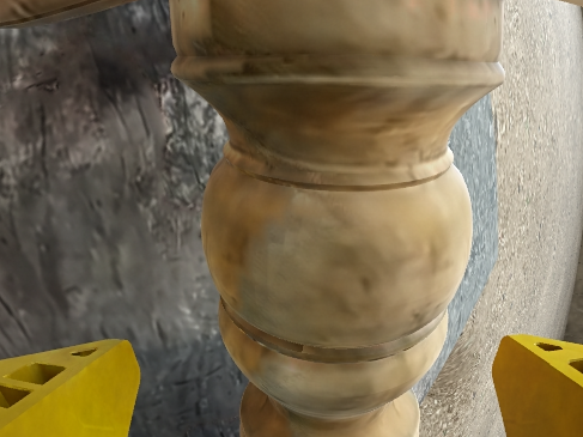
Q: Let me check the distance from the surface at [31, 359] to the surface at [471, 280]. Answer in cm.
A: About 52.2cm.
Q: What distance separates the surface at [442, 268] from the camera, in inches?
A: About 3.3in.
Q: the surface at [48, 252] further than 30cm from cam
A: No.
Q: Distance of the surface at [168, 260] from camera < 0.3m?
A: Yes.
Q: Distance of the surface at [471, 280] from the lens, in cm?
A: About 49.6cm.
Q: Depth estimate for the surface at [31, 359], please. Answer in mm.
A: About 73mm.
